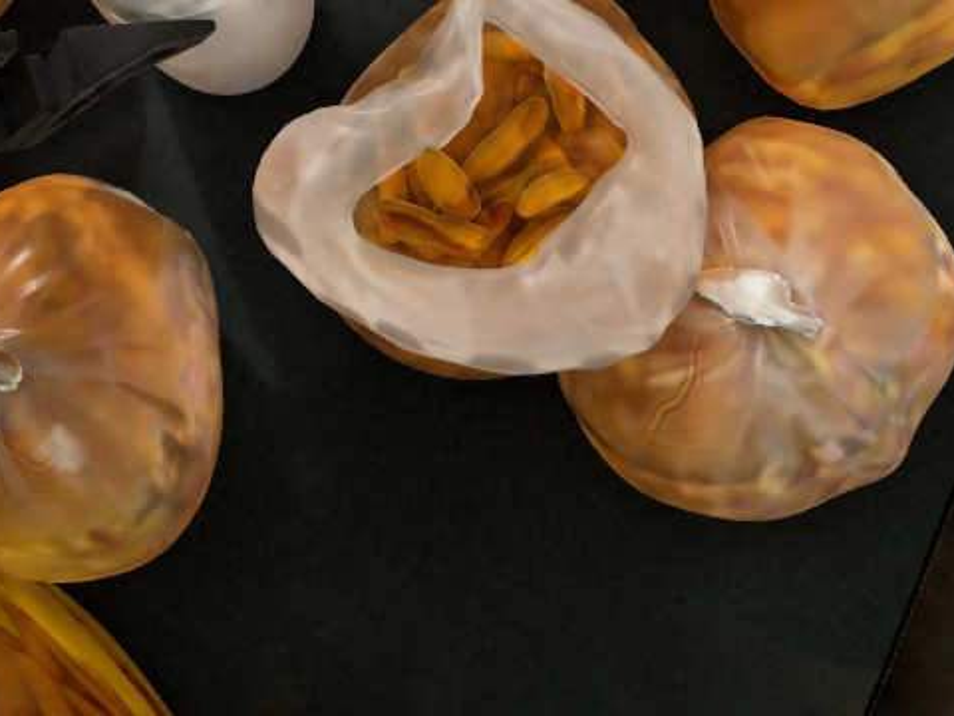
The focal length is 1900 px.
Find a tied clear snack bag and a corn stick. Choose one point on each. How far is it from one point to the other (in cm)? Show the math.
Tied clear snack bag: at (108, 390), depth ≈ 72.9 cm
Corn stick: at (513, 130), depth ≈ 73.9 cm
Difference in the image plane ≈ 18.6 cm
Depth difference = 73.9 - 72.9 = 1.0 cm
Total distance = √(difference in the image plane² + depth difference²) = √(18.6² + 1.0²) = 18.6 cm
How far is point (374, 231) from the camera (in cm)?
76.1
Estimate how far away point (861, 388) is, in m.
0.73
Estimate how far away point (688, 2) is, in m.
0.84
